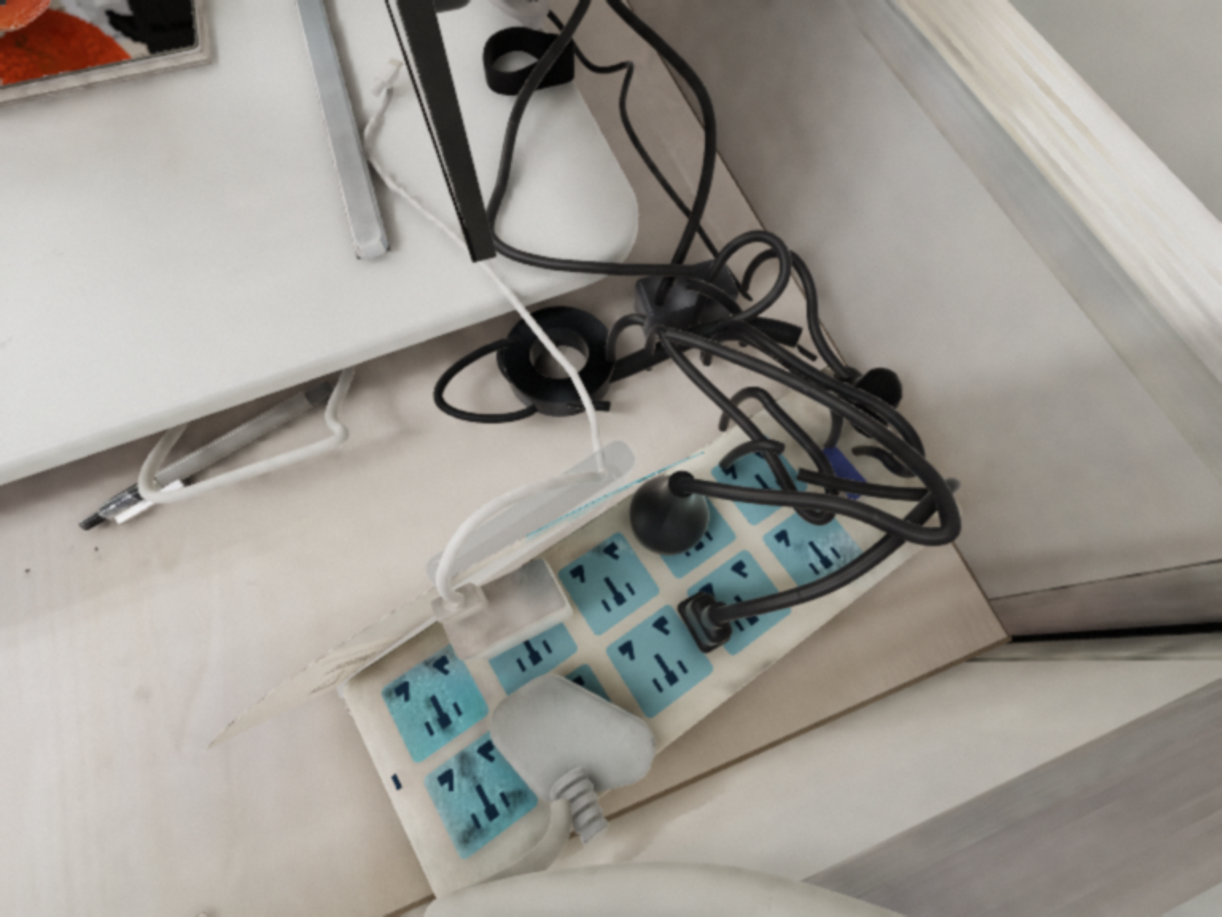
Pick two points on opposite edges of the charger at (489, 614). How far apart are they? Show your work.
True span ≈ 4.5 cm
Edge pixels: (447, 636), (558, 581)
Span in the image = √((558 - 447)² + (636 - 581)²) = 124 px
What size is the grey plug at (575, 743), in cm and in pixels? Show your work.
True span ≈ 5.0 cm
Edge pixels: (521, 687), (618, 788)
Span in the image = √((618 - 521)² + (788 - 687)²) = 140 px
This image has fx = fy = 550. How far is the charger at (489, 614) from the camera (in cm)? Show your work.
Depth = focal length · true span / span in the image = 550 · 4.5 / 124 = 20.0 cm
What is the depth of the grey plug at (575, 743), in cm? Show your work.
Depth = focal length · true span / span in the image = 550 · 5.0 / 140 = 19.6 cm
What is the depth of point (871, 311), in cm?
29.3
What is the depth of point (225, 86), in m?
0.322
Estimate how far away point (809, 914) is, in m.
0.066
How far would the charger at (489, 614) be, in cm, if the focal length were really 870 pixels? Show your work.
Depth = focal length · true span / span in the image = 870 · 4.5 / 124 = 31.6 cm
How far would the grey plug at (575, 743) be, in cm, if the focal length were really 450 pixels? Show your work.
Depth = focal length · true span / span in the image = 450 · 5.0 / 140 = 16.1 cm
